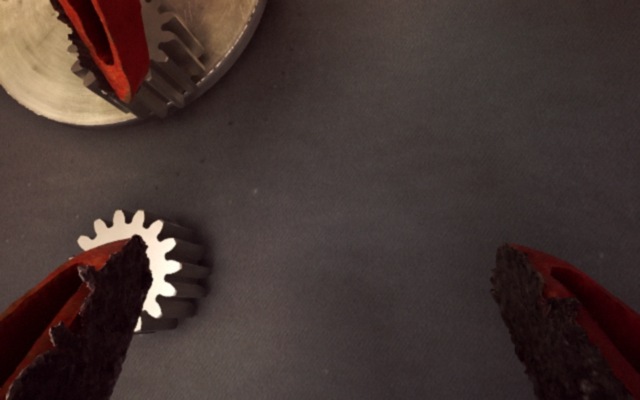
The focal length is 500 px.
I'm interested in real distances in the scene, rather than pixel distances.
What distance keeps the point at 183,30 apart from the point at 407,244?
0.112 metres

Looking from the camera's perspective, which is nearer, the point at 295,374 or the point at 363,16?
the point at 295,374

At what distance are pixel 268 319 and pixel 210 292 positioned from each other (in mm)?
25

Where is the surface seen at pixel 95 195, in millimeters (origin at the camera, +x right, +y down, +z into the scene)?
(-92, -2, 205)

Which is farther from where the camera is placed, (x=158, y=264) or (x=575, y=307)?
(x=158, y=264)

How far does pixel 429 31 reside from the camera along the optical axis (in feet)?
0.629

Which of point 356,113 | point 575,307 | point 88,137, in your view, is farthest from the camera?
point 88,137

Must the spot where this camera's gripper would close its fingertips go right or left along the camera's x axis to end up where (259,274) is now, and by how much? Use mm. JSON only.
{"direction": "left", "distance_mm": 23}

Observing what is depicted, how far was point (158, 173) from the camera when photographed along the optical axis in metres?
0.202

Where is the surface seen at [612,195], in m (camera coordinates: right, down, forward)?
(0.097, -0.002, 0.167)

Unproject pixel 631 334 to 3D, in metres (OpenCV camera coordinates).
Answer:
(0.039, 0.017, 0.063)

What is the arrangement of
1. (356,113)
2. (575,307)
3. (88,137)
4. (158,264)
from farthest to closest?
(88,137)
(356,113)
(158,264)
(575,307)

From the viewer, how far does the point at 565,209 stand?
169 mm

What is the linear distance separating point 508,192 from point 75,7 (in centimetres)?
14.0

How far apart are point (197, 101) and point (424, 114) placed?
9.1 cm

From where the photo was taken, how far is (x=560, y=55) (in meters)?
0.180

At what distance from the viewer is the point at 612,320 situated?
6.6 cm

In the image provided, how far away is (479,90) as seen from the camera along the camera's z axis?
18.3 centimetres

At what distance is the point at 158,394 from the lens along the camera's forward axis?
0.183m

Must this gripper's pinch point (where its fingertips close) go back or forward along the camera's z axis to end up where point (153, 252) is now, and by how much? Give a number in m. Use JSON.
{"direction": "forward", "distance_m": 0.078}

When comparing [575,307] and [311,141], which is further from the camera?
[311,141]

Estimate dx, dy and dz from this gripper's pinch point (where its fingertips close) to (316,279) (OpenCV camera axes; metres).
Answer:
(-0.002, 0.015, 0.091)

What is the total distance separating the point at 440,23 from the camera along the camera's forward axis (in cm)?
19.1

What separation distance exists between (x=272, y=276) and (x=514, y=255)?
11.8 centimetres

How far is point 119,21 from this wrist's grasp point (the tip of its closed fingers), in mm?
75

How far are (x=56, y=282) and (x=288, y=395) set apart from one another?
12.2 cm

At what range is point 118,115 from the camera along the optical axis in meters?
0.202
